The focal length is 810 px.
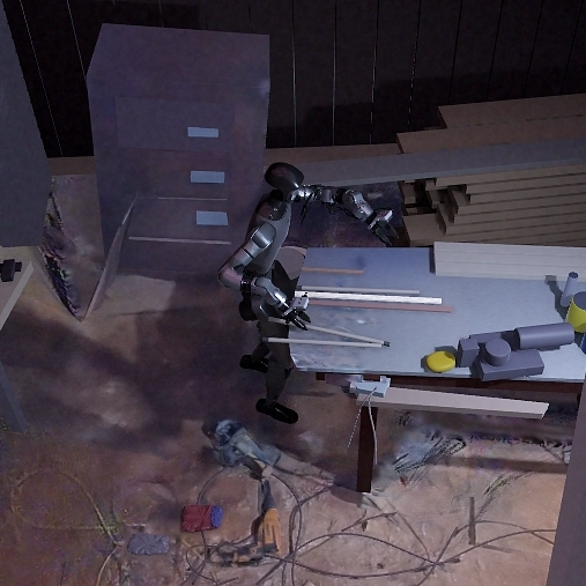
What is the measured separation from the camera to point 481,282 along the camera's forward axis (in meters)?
3.16

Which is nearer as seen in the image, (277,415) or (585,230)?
(277,415)

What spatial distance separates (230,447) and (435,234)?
143.0cm

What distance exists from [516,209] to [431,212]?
1.659 ft

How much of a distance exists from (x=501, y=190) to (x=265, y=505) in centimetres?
178.1

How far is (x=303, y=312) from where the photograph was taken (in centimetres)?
298.6

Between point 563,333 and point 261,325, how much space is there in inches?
45.43

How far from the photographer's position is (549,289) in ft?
10.24

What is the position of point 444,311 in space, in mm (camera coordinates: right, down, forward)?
(570, 70, 3043)

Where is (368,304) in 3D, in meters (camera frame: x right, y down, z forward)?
(0.286, 0.044, 3.075)

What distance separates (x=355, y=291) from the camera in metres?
3.13

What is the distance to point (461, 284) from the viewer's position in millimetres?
3150

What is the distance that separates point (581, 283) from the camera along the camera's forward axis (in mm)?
3140

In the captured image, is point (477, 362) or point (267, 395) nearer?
point (477, 362)

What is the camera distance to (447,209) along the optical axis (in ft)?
12.91

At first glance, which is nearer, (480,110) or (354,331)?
(354,331)

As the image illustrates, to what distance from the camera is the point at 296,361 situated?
2898mm
